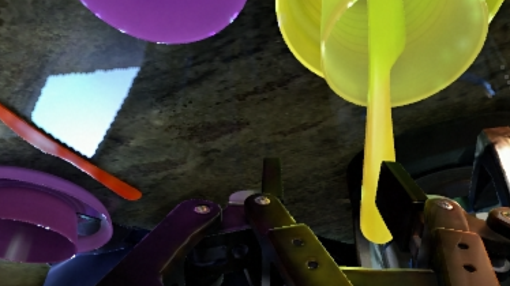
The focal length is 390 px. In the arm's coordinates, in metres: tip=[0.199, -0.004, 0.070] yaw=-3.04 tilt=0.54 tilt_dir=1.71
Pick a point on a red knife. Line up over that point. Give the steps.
Red knife: pixel (21, 125)
Going straight down, the gripper lands at: (304, 1)
Offset right in the picture ≈ -0.236 m
Offset up in the picture ≈ -0.127 m
Picture right, in the arm's axes = (cos(yaw), sin(yaw)) = (cos(-3.04), sin(-3.04)) = (-0.995, -0.101)
Picture up, in the arm's axes = (-sin(yaw), cos(yaw)) = (0.101, -0.995)
Move = offset right × picture right + offset up × picture up = -0.236 × (-0.995, -0.101) + (-0.127) × (0.101, -0.995) = (0.222, 0.150) m
Target = tip + move = (0.199, -0.004) + (0.222, 0.150) = (0.421, 0.146) m
Length of the move = √(0.222² + 0.150²) = 0.268 m
Lined up already (within 0.02 m)? 0.268 ≥ 0.02, so no
